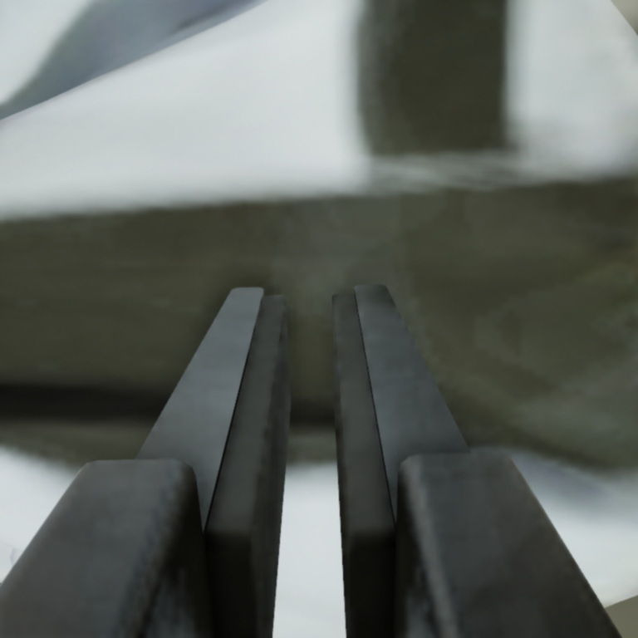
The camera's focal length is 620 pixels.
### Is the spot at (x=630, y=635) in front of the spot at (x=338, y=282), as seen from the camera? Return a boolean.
False

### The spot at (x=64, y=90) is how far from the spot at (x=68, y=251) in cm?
Approximately 6.0 cm.

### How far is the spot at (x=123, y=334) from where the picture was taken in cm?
Approximately 10.5 cm.

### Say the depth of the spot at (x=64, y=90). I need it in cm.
Approximately 13.9 cm.

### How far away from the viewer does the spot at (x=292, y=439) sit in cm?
Approximately 11.7 cm.

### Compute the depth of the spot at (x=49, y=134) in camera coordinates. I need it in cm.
Approximately 10.0 cm.

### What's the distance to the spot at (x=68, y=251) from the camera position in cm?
Approximately 9.8 cm.

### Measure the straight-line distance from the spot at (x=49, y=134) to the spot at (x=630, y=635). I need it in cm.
Approximately 170.3 cm.

